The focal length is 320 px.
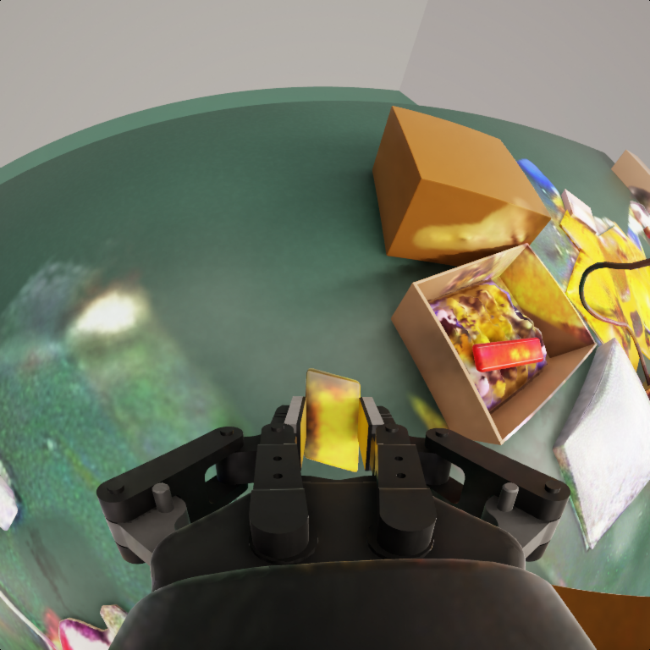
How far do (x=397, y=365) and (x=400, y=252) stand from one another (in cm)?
13.1

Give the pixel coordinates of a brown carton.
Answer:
[485,198]

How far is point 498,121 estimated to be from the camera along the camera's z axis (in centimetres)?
68.7

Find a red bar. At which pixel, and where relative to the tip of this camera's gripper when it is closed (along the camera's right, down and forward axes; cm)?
[495, 357], offset (14.0, -1.9, 8.8)

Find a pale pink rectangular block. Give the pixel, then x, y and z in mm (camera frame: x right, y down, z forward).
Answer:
(583, 217), at (545, -226, 483)

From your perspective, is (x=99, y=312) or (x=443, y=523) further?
(x=99, y=312)

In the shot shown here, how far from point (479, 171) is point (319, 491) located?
0.336 metres

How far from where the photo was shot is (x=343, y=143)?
45.3 centimetres

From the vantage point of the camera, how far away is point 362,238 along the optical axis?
1.166 feet

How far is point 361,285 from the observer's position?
32.3 cm

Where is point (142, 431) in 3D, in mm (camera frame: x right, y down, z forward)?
(-153, 89, 224)

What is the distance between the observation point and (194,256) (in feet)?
1.018

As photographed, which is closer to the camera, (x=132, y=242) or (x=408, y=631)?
(x=408, y=631)

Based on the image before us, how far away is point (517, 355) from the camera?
24.3 cm

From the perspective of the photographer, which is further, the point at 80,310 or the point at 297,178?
the point at 297,178

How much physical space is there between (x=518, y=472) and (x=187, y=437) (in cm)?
23.4

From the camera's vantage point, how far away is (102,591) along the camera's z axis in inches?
5.87

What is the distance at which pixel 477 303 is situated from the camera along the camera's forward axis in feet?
0.922

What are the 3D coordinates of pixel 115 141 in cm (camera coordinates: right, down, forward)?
(-36.4, -31.9, 40.1)

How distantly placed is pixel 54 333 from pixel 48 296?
0.175 ft
